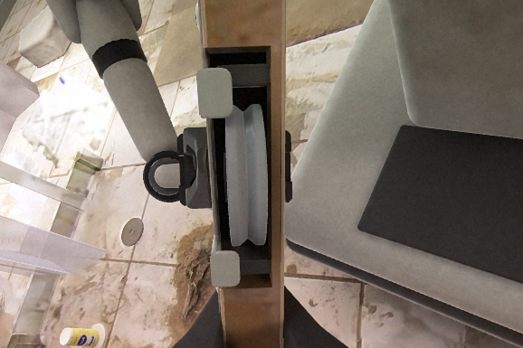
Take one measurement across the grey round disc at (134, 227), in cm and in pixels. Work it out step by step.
Real span: about 8.4 cm
Edges: (125, 245), (139, 218)
Apparent span = sqrt((139 - 125)^2 + (245 - 218)^2) = 30 px
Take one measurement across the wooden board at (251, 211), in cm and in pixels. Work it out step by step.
Real span: about 1.7 cm
Edges: (212, 211), (284, 211)
Apparent span = 284 - 212 = 72 px
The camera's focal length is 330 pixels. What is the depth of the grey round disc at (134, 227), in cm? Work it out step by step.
Distance from the camera = focal length * real span / apparent span = 330 * 8.4 / 30 = 92.4 cm
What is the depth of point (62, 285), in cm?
100.3
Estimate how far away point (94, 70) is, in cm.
144.2
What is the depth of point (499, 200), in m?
0.340
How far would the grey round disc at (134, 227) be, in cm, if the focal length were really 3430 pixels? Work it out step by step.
Distance from the camera = focal length * real span / apparent span = 3430 * 8.4 / 30 = 960.4 cm
